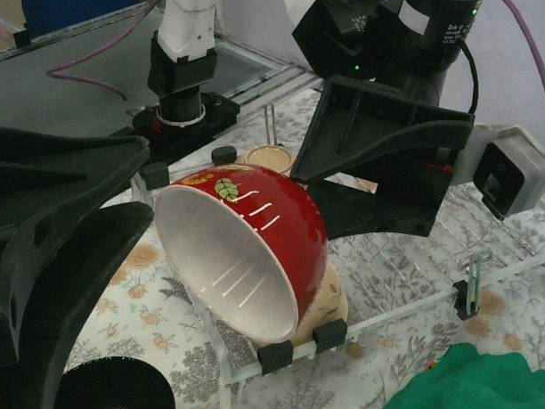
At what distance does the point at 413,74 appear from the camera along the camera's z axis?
444 mm

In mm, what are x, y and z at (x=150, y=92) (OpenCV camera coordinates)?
(-215, -197, 999)

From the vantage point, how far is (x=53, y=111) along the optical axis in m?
0.941

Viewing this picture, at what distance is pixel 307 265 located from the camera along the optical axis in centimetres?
30.8

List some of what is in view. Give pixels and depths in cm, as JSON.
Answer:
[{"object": "silver wire dish rack", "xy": [284, 352], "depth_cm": 49.4}, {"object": "red bowl", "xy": [264, 274], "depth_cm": 39.5}]

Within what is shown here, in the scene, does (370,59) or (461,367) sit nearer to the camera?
(370,59)

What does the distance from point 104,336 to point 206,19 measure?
1.318ft

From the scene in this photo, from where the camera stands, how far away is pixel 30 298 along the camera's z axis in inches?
8.66

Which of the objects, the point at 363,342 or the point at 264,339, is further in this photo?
the point at 363,342

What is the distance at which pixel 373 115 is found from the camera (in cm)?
38.7

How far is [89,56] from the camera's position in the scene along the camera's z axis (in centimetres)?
71.8

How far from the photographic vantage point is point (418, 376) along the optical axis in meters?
0.534

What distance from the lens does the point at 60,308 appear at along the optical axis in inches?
8.53

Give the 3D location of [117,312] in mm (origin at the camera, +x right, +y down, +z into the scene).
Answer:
(-170, 119, 628)

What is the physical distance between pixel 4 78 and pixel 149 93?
26.3cm

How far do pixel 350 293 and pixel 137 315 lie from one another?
242mm

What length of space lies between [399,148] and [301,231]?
0.104 m

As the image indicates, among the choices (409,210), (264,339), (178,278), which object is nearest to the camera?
(264,339)
